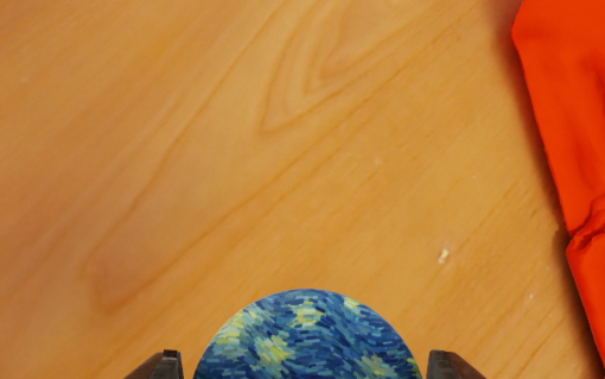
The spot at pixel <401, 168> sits 208 mm from the camera.
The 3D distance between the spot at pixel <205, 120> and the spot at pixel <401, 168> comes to 83 mm.
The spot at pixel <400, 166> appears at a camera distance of 208 mm.
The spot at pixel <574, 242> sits 194 mm from the camera.
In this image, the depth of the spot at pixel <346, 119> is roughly 213 mm.
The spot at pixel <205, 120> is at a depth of 213 mm.
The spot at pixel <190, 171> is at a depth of 209 mm.
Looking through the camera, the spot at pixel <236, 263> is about 201 mm away.
